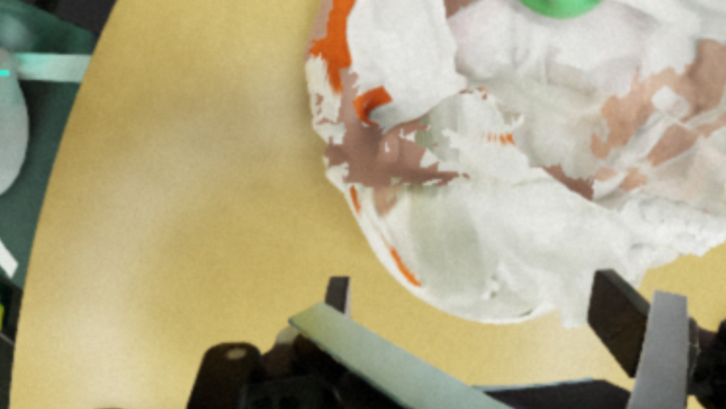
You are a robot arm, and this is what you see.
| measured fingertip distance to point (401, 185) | 7.2 centimetres |
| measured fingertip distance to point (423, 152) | 7.6 centimetres |
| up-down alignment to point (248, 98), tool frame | up: 5.8 centimetres |
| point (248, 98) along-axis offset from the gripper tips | 17.7 centimetres |
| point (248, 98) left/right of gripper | left |
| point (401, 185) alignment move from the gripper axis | left: 2.2 centimetres; up: 2.0 centimetres |
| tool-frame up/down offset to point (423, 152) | up: 3.6 centimetres |
